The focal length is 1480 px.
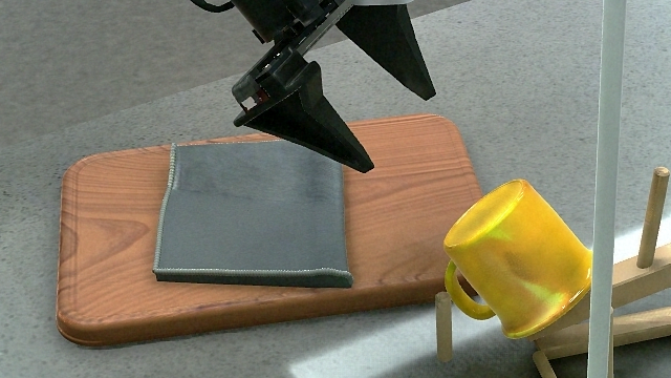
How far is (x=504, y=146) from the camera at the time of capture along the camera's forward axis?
1.148 meters

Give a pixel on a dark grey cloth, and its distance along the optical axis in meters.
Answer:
(253,175), 1.089 meters

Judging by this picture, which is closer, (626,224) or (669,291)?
(669,291)

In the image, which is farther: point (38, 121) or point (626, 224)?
point (38, 121)

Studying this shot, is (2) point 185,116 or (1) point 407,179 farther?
(2) point 185,116

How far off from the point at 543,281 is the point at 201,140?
39.2cm

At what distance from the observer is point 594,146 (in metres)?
1.140

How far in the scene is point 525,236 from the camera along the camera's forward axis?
2.882 ft

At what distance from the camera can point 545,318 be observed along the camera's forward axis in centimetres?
88.6

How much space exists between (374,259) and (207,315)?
0.401ft

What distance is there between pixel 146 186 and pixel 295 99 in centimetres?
26.8

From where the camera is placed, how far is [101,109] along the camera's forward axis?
278.7 centimetres

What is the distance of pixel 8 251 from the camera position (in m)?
1.078

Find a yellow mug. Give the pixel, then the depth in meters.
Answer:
[538,255], 0.880 meters

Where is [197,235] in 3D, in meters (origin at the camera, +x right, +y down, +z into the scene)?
(-0.097, 0.033, 1.035)

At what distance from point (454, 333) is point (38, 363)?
0.901ft

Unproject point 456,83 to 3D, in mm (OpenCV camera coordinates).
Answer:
(101, -88, 1230)

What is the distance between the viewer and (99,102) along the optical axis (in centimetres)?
281.0

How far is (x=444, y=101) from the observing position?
3.965 ft
